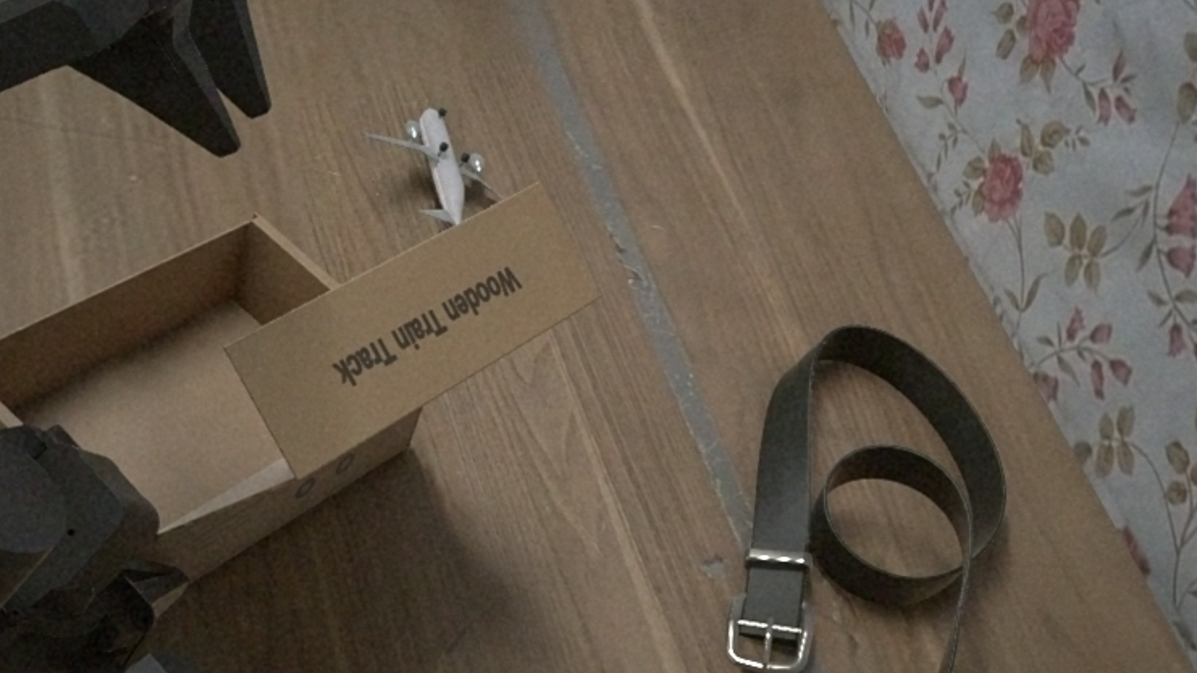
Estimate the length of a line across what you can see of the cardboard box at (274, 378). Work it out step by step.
True size ≈ 15.7 cm
Edge pixels: (209, 238), (329, 496)
Size in the image = sqrt((329 - 209)^2 + (496 - 238)^2) = 285 px
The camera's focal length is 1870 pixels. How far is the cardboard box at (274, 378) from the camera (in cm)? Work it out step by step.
Distance from the camera = focal length * true size / size in the image = 1870 * 15.7 / 285 = 103.0 cm
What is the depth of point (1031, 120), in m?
1.265
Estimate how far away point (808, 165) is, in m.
1.335
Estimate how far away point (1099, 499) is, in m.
1.186
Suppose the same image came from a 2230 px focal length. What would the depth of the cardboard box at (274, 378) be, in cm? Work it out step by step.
Distance from the camera = focal length * true size / size in the image = 2230 * 15.7 / 285 = 122.8 cm
